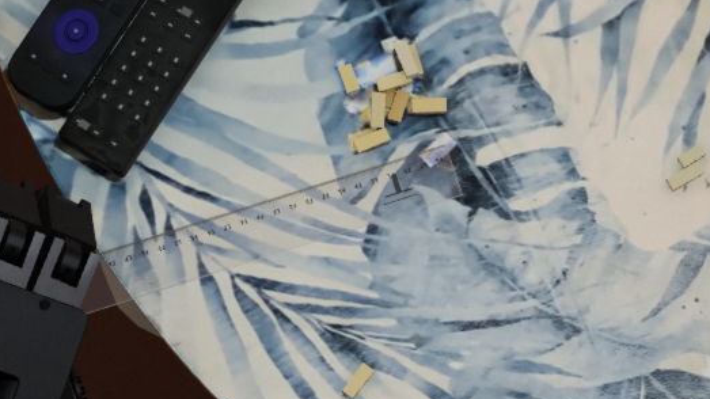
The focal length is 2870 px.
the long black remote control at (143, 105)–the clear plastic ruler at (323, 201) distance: 11 cm
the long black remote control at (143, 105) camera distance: 153 cm
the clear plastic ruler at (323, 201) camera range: 154 cm
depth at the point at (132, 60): 154 cm
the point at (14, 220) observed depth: 140 cm
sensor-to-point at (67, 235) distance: 141 cm
